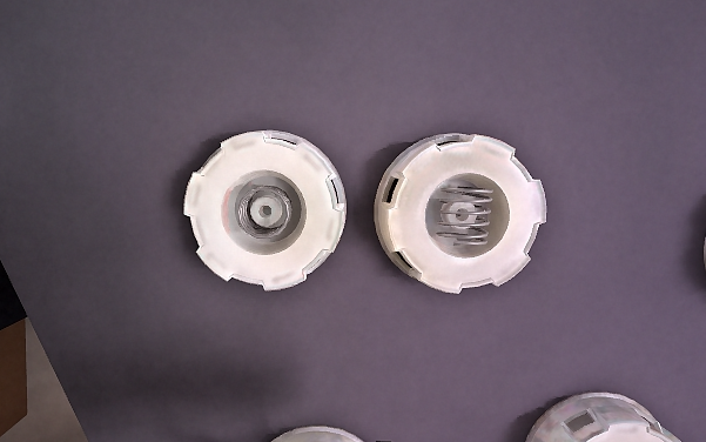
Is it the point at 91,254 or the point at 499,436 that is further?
the point at 499,436

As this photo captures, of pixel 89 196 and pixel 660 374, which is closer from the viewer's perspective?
pixel 89 196

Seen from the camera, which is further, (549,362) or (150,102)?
(549,362)

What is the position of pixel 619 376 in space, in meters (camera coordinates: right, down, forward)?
(0.118, 0.070, 0.187)

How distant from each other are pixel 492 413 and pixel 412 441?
0.04 meters

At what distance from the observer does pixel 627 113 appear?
0.17m

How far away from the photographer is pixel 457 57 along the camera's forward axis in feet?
0.53

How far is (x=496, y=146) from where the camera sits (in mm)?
151

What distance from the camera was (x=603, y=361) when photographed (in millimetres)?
186

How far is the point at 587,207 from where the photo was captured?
6.93 inches

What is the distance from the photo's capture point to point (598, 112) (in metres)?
0.17

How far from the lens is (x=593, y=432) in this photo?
170mm

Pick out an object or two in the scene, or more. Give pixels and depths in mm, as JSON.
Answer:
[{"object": "white disc", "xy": [302, 162], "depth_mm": 144}]

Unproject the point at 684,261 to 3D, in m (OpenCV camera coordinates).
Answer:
(0.143, 0.018, 0.183)

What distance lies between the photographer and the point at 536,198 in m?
0.15

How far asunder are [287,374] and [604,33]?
7.77 inches

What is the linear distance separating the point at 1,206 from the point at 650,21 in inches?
11.12
